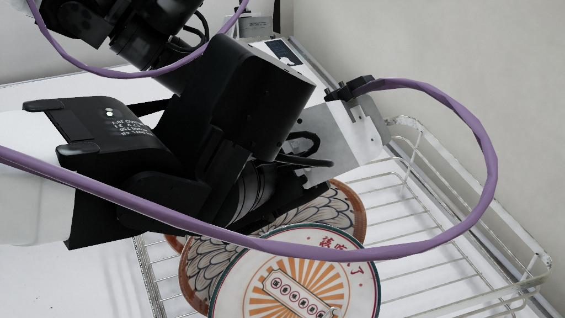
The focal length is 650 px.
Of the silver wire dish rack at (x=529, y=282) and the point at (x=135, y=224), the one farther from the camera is the silver wire dish rack at (x=529, y=282).
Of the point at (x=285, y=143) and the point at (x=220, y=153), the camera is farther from the point at (x=285, y=143).
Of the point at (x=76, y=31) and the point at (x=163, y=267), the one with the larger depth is the point at (x=163, y=267).
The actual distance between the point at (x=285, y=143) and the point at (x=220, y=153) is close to 5in.
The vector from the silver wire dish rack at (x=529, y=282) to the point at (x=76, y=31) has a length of 21in.
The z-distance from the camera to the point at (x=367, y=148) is 19in.
